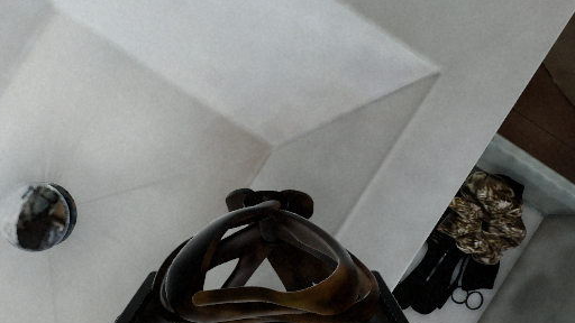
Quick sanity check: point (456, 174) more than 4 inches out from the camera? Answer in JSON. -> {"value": true}
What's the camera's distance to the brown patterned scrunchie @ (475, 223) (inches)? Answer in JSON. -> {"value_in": 16.8}
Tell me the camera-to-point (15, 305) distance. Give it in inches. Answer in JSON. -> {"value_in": 11.4}
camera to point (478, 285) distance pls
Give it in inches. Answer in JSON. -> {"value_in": 18.1}
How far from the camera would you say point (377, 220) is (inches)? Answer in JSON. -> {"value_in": 7.4}
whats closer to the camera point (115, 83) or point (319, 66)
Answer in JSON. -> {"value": "point (319, 66)"}
